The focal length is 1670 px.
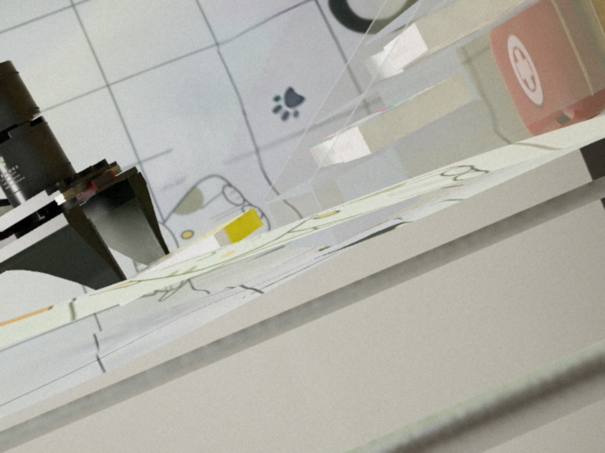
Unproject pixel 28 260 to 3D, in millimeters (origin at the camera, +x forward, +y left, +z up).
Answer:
(1280, 210, -26)

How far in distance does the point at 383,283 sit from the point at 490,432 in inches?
46.08

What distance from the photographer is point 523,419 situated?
0.654 m

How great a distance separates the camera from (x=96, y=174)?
4.248 ft

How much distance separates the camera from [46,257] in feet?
4.180

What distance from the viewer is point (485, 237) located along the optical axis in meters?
1.836

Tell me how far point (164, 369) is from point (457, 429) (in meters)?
1.164

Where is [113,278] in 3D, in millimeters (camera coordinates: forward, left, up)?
(1269, 144, -40)

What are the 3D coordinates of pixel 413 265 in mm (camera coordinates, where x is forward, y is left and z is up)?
(1827, -121, -43)

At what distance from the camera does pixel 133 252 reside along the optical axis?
133.6cm

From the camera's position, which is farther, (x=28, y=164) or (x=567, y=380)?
(x=28, y=164)

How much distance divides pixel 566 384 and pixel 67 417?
1186mm

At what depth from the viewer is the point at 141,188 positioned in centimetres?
133.3

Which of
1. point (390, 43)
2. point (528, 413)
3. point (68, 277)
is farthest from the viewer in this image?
point (68, 277)

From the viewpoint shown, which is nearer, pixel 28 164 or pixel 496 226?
pixel 28 164

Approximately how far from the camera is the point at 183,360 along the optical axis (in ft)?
5.892

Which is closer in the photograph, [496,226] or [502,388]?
[502,388]

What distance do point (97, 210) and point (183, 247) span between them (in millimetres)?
96

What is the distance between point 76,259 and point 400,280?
0.625m

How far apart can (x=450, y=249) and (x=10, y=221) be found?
2.178 feet

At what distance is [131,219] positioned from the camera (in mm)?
1328

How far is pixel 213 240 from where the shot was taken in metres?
1.218

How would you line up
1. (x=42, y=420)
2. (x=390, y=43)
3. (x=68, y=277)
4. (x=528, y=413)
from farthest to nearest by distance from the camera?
(x=42, y=420) > (x=68, y=277) > (x=390, y=43) > (x=528, y=413)
